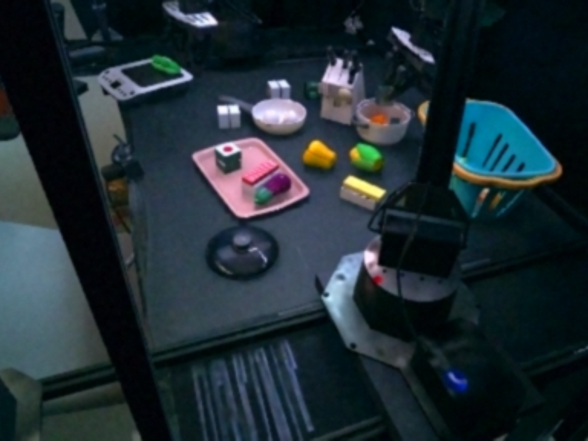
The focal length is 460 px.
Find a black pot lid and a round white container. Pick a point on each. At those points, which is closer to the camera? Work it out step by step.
Black pot lid: at (247, 241), depth ≈ 71.6 cm
Round white container: at (371, 133), depth ≈ 98.3 cm
Depths: 71.6 < 98.3
Closer: black pot lid
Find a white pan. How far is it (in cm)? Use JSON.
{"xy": [280, 104], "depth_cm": 106.3}
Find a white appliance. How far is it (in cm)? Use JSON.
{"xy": [130, 91], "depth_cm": 103.0}
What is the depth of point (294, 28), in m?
1.445
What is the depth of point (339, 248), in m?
0.761
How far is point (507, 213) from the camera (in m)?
0.843
